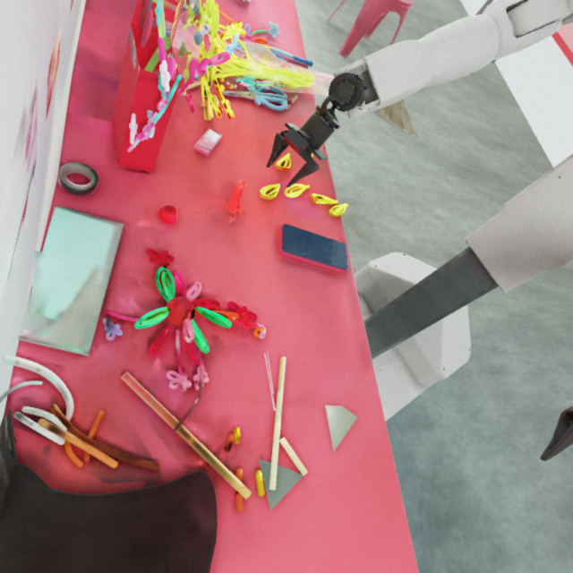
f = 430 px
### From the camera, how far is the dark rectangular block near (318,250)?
Approx. 92.1 cm

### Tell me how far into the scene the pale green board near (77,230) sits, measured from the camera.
Approx. 69.8 cm

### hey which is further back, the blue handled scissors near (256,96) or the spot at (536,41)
The blue handled scissors near (256,96)

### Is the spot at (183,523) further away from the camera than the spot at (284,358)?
No

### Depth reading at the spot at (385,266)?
Approx. 156.1 cm

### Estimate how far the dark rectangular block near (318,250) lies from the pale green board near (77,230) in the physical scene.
Approx. 46.5 cm

